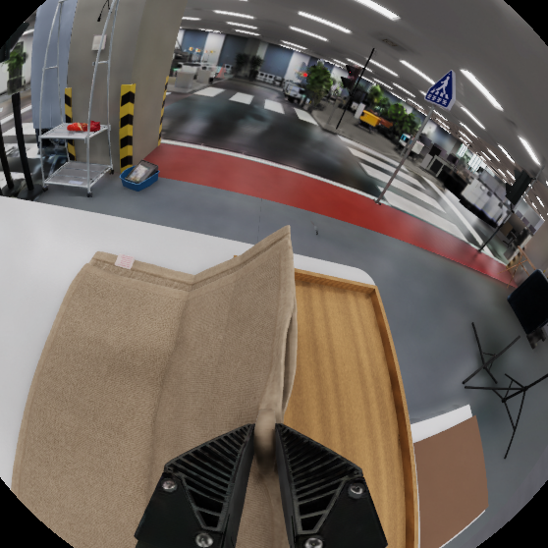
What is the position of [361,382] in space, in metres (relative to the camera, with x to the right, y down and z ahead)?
(0.122, 0.153, 0.298)

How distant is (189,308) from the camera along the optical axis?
28.0 cm

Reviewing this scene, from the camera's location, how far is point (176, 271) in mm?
324

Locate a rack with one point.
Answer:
(86, 137)

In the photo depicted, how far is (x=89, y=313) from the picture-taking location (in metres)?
0.23

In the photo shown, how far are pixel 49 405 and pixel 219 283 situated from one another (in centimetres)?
25.8

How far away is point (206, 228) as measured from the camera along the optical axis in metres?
1.57

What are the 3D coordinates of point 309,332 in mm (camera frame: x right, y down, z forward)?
(50, 82, 328)

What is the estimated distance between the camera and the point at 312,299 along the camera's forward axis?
368 mm

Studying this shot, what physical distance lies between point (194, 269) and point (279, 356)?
0.24 m

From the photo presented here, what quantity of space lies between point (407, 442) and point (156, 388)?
1.062 feet

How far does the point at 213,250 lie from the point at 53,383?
30.4cm

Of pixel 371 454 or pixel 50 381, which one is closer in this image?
pixel 50 381

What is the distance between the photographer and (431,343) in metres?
1.50

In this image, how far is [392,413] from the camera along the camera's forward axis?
275 mm

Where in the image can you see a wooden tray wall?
[396,381]

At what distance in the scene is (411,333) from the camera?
4.948 feet

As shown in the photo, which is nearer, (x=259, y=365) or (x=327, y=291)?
(x=259, y=365)

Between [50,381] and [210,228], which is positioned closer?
[50,381]
